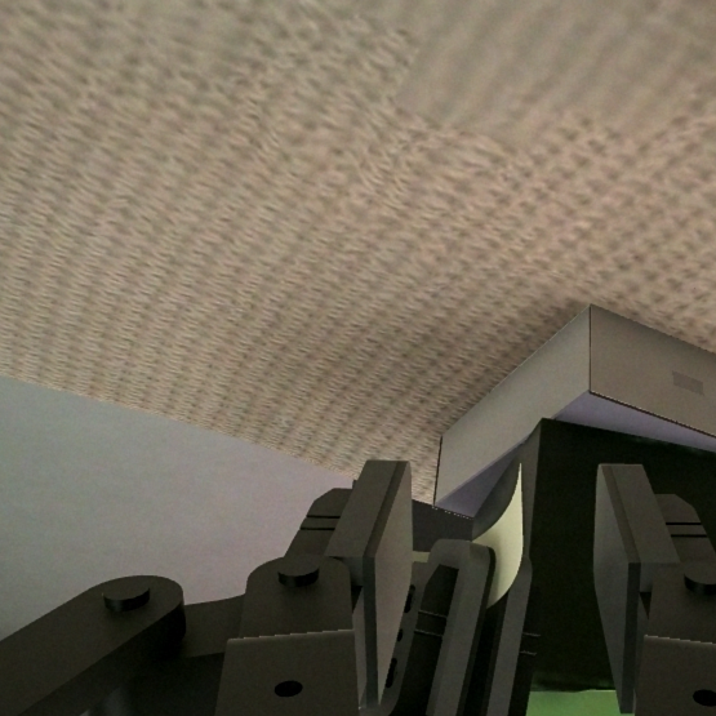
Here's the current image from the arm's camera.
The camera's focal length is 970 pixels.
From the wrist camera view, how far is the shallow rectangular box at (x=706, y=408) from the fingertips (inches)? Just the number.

9.5

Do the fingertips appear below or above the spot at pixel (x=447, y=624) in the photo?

above

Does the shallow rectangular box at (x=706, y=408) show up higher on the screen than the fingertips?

yes

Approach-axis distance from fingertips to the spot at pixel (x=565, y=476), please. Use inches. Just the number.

7.8

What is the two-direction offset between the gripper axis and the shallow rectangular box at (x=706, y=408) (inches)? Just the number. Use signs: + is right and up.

3.1, -2.1

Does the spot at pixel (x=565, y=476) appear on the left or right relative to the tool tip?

right

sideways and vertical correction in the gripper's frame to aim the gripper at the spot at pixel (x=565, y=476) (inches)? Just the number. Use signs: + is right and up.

0.8, -2.8

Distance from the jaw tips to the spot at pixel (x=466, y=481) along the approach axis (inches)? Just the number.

10.1

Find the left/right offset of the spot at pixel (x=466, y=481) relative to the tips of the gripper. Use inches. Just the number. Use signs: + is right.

-0.7

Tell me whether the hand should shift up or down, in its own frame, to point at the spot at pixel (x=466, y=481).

down

